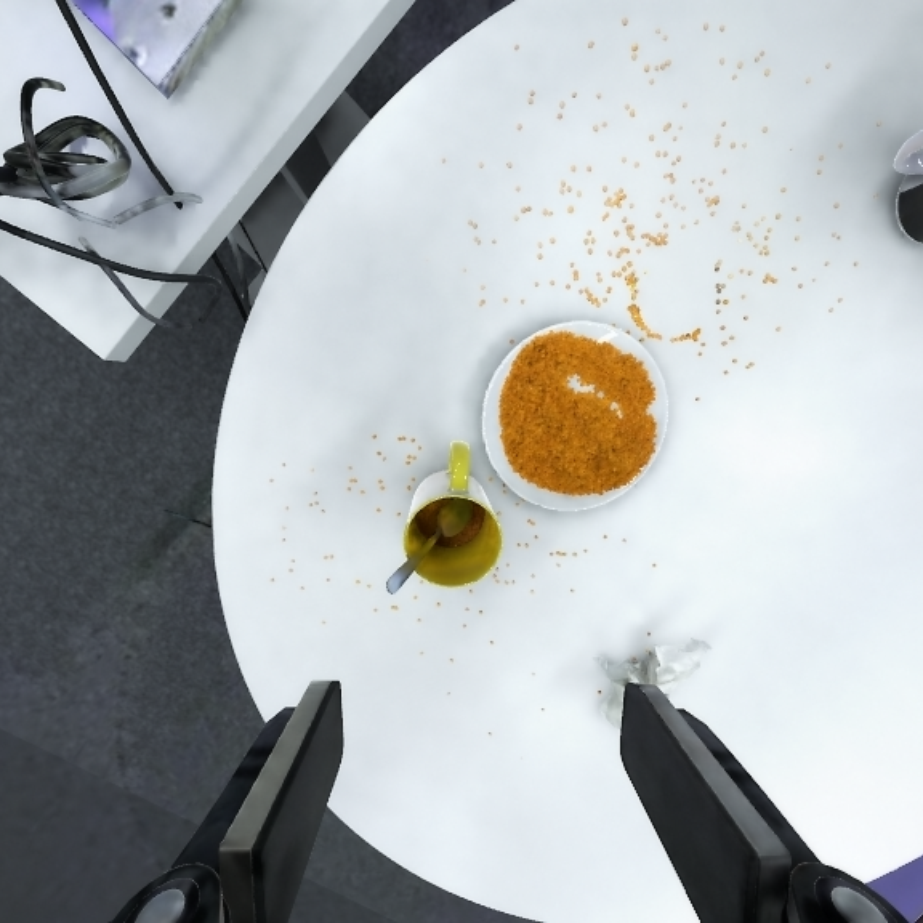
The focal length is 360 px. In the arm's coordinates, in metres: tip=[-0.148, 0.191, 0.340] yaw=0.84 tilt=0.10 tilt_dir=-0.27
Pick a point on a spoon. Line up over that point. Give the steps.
Spoon: at (449, 515)
Spot straight below the gripper: (445, 463)
Gap right in the picture ≈ 0.004 m
Gap up in the picture ≈ -0.048 m
Picture right, in the arm's axes = (cos(yaw), sin(yaw)) = (cos(0.84), sin(0.84)) = (0.667, 0.745)
Picture up, in the arm's axes = (-sin(yaw), cos(yaw)) = (-0.745, 0.667)
Move = gap right × picture right + gap up × picture up = 0.004 × (0.667, 0.745) + (-0.048) × (-0.745, 0.667) = (0.038, -0.029) m
New position = tip + move = (-0.148, 0.191) + (0.038, -0.029) = (-0.110, 0.162) m
Distance to move = √(0.038² + (-0.029)²) = 0.048 m
Lined up before the move (within 0.02 m)? 0.048 ≥ 0.02, so no
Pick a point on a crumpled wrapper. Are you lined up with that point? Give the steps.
Crumpled wrapper: at (672, 670)
Spot straight below the gripper: (445, 463)
Gap right in the picture ≈ 0.263 m
Gap up in the picture ≈ -0.242 m
Picture right, in the arm's axes = (cos(yaw), sin(yaw)) = (cos(0.84), sin(0.84)) = (0.667, 0.745)
Picture up, in the arm's axes = (-sin(yaw), cos(yaw)) = (-0.745, 0.667)
Move = gap right × picture right + gap up × picture up = 0.263 × (0.667, 0.745) + (-0.242) × (-0.745, 0.667) = (0.356, 0.035) m
New position = tip + move = (-0.148, 0.191) + (0.356, 0.035) = (0.208, 0.226) m
Distance to move = √(0.356² + 0.035²) = 0.358 m
Lined up (within 0.02 m)? 0.358 ≥ 0.02, so no
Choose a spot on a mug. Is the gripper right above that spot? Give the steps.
Mug: at (483, 547)
Spot straight below the gripper: (445, 463)
Gap right in the picture ≈ 0.034 m
Gap up in the picture ≈ -0.070 m
Picture right, in the arm's axes = (cos(yaw), sin(yaw)) = (cos(0.84), sin(0.84)) = (0.667, 0.745)
Picture up, in the arm's axes = (-sin(yaw), cos(yaw)) = (-0.745, 0.667)
Move = gap right × picture right + gap up × picture up = 0.034 × (0.667, 0.745) + (-0.070) × (-0.745, 0.667) = (0.075, -0.021) m
New position = tip + move = (-0.148, 0.191) + (0.075, -0.021) = (-0.073, 0.170) m
Distance to move = √(0.075² + (-0.021)²) = 0.078 m
Lined up (within 0.02 m)? 0.078 ≥ 0.02, so no
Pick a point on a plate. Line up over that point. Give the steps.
Plate: at (604, 332)
Spot straight below the gripper: (445, 463)
Gap right in the picture ≈ 0.154 m
Gap up in the picture ≈ 0.131 m
Picture right, in the arm's axes = (cos(yaw), sin(yaw)) = (cos(0.84), sin(0.84)) = (0.667, 0.745)
Picture up, in the arm's axes = (-sin(yaw), cos(yaw)) = (-0.745, 0.667)
Move = gap right × picture right + gap up × picture up = 0.154 × (0.667, 0.745) + 0.131 × (-0.745, 0.667) = (0.005, 0.202) m
New position = tip + move = (-0.148, 0.191) + (0.005, 0.202) = (-0.143, 0.393) m
Distance to move = √(0.005² + 0.202²) = 0.202 m
Lined up before the move (within 0.02 m)? 0.202 ≥ 0.02, so no
